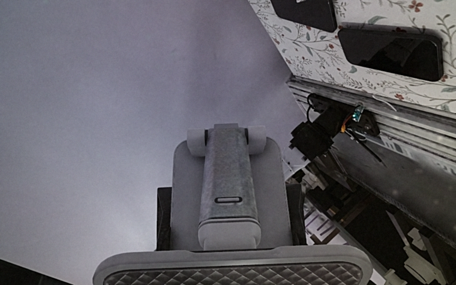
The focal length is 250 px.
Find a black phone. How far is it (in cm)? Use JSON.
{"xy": [405, 46], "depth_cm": 31.6}
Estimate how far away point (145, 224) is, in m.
0.812
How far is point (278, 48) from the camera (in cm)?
63.9
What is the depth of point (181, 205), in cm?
14.0
